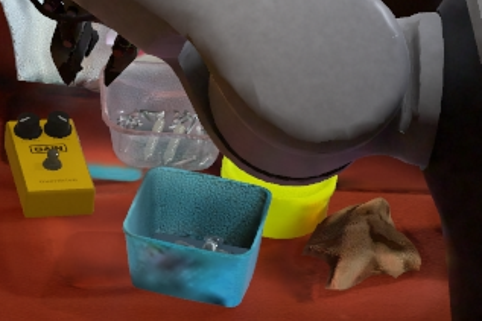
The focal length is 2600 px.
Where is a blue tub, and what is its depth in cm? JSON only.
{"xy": [164, 210], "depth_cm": 215.0}
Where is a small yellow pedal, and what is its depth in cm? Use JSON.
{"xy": [52, 184], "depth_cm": 216.2}
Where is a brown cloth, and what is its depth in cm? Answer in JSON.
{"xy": [347, 245], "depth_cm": 212.0}
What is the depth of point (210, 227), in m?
2.146
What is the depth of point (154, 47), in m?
1.622
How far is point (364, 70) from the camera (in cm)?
156.8
